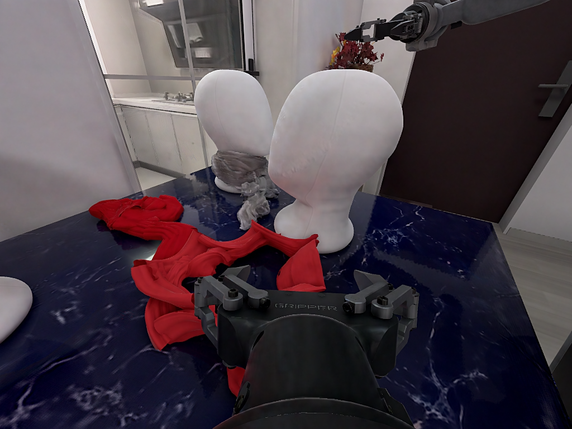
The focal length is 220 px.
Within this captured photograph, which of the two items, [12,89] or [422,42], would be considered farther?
[422,42]

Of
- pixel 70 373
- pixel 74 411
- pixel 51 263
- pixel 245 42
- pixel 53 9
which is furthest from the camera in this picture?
pixel 245 42

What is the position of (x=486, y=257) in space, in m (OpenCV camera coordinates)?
(0.369, 0.080, 0.413)

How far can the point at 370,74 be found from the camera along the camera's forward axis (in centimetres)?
30.1

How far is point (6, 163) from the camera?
0.405 meters

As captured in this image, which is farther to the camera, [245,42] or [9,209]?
[245,42]

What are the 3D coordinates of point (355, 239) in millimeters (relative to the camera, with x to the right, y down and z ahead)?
(139, 51, 448)

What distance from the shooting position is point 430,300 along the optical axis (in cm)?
32.8

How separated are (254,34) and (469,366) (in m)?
1.451

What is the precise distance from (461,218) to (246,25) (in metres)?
1.233

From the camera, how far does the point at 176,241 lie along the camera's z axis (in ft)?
1.275

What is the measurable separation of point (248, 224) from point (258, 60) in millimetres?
1123

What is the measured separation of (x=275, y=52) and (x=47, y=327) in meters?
1.314

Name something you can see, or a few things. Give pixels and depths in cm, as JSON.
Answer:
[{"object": "grey scarf", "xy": [255, 180], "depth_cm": 58.5}, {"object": "bright red scarf", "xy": [155, 211], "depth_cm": 46.2}]

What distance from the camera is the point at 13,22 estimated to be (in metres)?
0.370

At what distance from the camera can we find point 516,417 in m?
0.215

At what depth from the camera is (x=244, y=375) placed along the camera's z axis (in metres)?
0.077

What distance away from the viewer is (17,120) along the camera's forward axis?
40.2 centimetres
